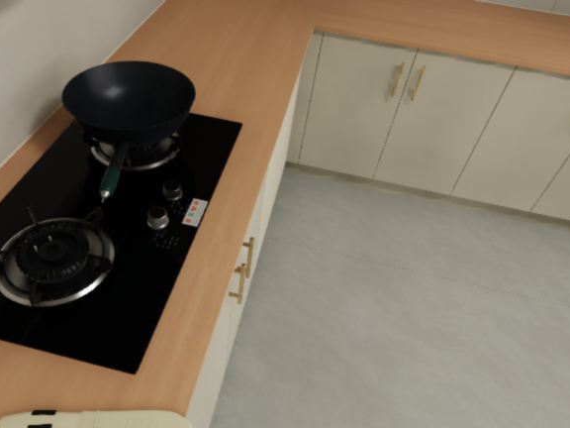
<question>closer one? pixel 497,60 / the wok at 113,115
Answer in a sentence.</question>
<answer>From the camera's viewpoint, the closer of pixel 497,60 and the wok at 113,115 is the wok at 113,115.</answer>
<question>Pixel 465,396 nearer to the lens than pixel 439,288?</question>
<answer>yep</answer>
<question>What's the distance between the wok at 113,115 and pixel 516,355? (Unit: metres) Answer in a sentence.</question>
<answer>The estimated distance from pixel 516,355 to the wok at 113,115 is 1.64 meters.</answer>
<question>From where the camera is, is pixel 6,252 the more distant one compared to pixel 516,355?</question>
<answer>nope</answer>
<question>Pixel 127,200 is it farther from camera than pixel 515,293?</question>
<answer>nope</answer>
